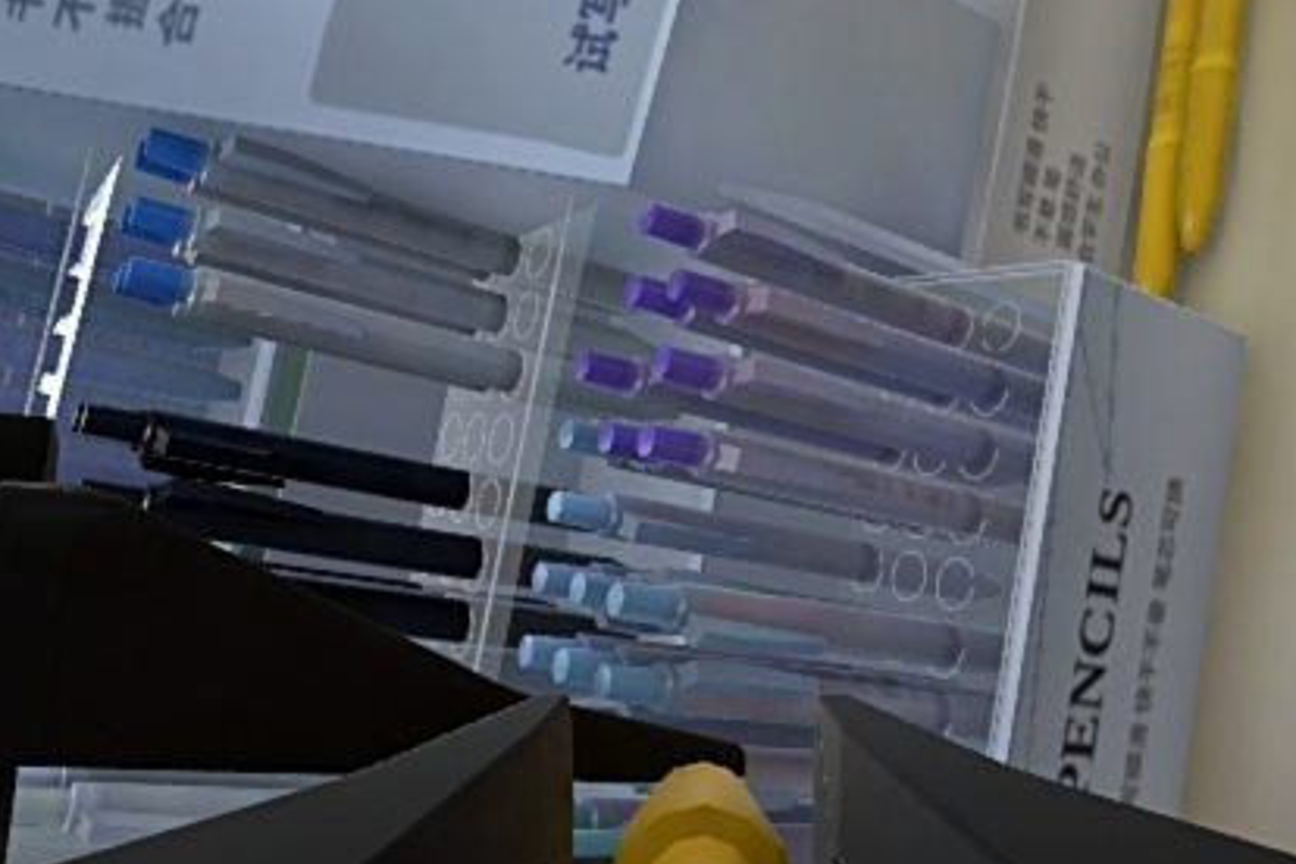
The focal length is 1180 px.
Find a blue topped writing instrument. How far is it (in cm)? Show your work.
Pixel: (201, 289)
Endpoints: (125, 272), (522, 371)
Apparent size = √((522 - 125)² + (371 - 272)²) = 409 px
Physical size ≈ 9.1 cm
Depth = focal length × physical size / apparent size = 1180 × 9.1 / 409 = 26.3 cm
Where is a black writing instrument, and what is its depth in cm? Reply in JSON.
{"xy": [176, 505], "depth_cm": 24.9}
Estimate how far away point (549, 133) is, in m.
0.265
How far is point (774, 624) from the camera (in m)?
0.244
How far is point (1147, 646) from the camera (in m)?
0.283
